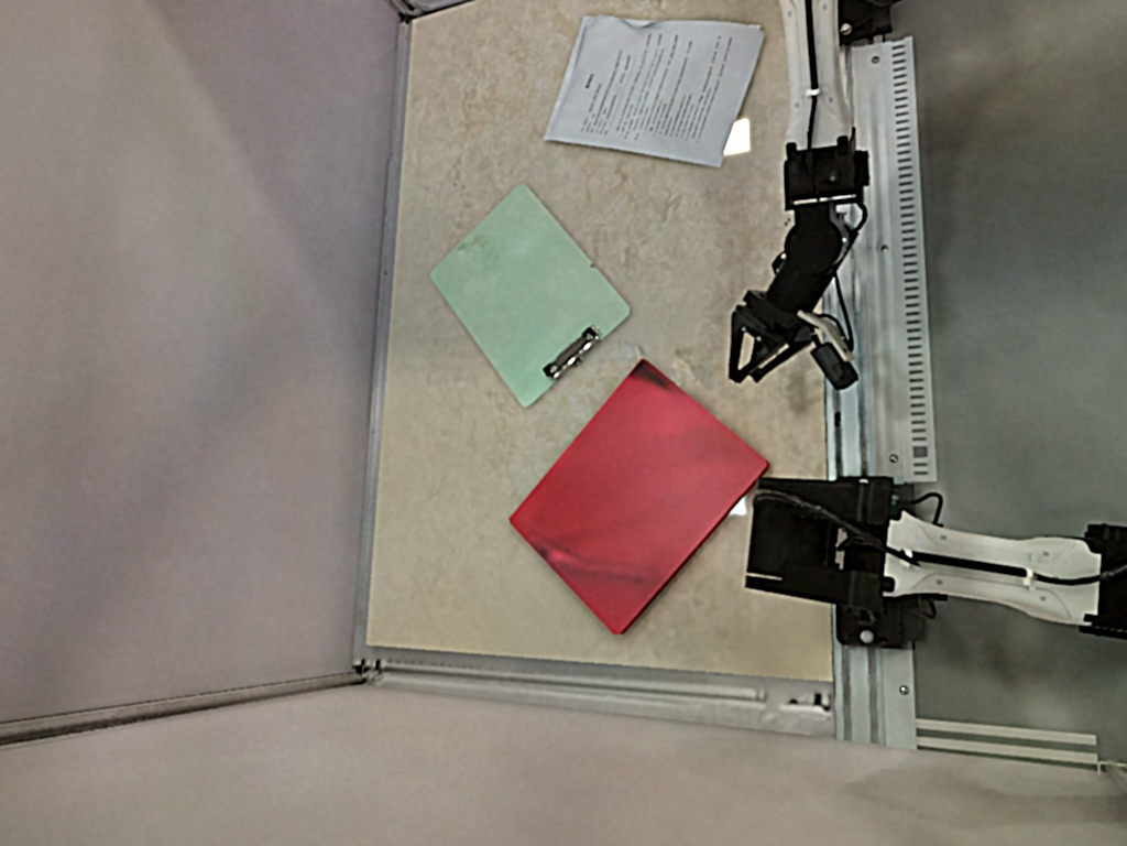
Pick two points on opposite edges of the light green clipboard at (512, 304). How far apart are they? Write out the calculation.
True span ~ 21.9 cm
Endpoints: (474, 338), (579, 248)
Apparent span = sqrt((579 - 474)**2 + (338 - 248)**2) = 138 px
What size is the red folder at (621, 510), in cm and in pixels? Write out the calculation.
True span ~ 31.0 cm
Endpoints: (562, 580), (707, 410)
Apparent span = sqrt((707 - 562)**2 + (580 - 410)**2) = 223 px
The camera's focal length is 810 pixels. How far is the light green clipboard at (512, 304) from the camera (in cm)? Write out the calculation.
Distance = focal length * true span / apparent span = 810 * 21.9 / 138 = 128.5 cm
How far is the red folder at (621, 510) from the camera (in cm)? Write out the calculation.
Distance = focal length * true span / apparent span = 810 * 31.0 / 223 = 112.6 cm
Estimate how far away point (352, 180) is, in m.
1.366
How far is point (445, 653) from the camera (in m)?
1.232
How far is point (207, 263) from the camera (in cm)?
108.0
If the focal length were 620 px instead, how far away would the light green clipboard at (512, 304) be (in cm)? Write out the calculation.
Distance = focal length * true span / apparent span = 620 * 21.9 / 138 = 98.4 cm
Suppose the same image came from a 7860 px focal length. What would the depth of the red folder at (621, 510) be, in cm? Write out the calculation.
Distance = focal length * true span / apparent span = 7860 * 31.0 / 223 = 1092.6 cm
